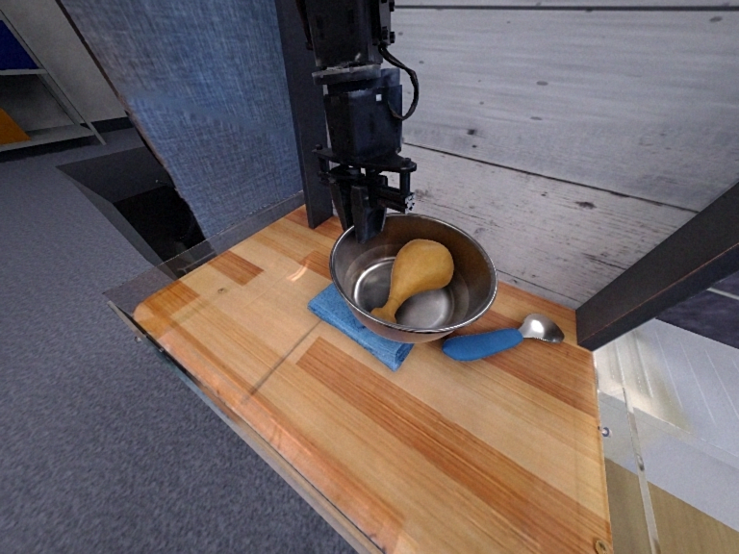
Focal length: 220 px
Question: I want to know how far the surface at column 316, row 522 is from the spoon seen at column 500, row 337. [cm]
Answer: About 67.0 cm

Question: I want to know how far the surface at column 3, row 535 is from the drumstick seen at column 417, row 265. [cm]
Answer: About 108.8 cm

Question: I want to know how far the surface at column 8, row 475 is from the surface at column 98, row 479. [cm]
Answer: About 22.7 cm

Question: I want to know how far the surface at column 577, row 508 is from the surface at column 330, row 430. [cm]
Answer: About 16.0 cm

